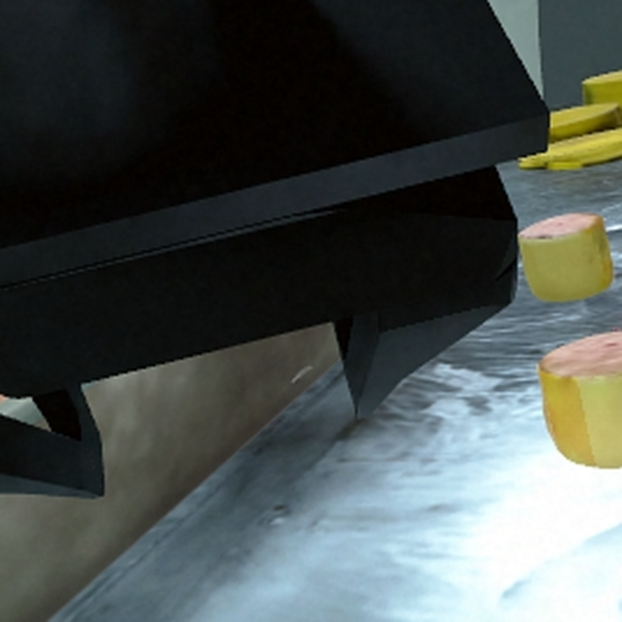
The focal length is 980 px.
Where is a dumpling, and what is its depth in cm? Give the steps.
Pixel: (579, 240)
Edge pixels: (523, 266), (610, 249)
Size in the image = √((610 − 523)² + (266 − 249)²) = 89 px
True size ≈ 3.8 cm
Distance from the camera = focal length × true size / size in the image = 980 × 3.8 / 89 = 41.8 cm
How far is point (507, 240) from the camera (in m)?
0.121
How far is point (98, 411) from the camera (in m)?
0.265
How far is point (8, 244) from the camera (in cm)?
10.4
